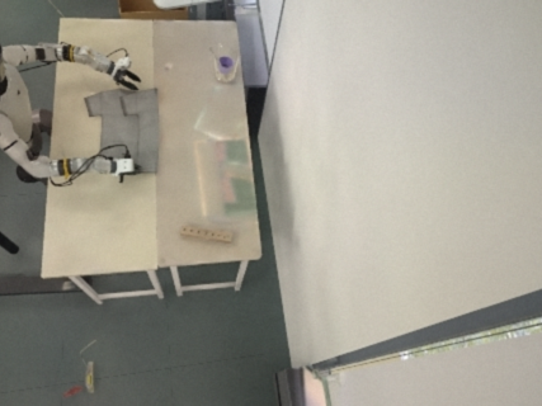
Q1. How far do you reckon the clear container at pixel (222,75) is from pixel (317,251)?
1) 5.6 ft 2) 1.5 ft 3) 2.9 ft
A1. 3)

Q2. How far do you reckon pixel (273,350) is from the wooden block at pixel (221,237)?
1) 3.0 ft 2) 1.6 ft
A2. 1)

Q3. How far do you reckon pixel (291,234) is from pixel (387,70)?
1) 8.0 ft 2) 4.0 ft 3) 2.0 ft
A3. 2)

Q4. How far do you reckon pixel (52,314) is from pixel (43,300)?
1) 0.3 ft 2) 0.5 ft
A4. 1)

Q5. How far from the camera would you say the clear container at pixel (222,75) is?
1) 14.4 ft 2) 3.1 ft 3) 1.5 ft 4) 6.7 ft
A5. 4)

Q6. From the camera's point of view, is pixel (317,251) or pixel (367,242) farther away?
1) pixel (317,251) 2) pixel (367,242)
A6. 1)

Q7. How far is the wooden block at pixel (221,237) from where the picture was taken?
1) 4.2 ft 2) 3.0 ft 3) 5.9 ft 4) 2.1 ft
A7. 3)

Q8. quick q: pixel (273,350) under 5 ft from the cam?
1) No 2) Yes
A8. 1)

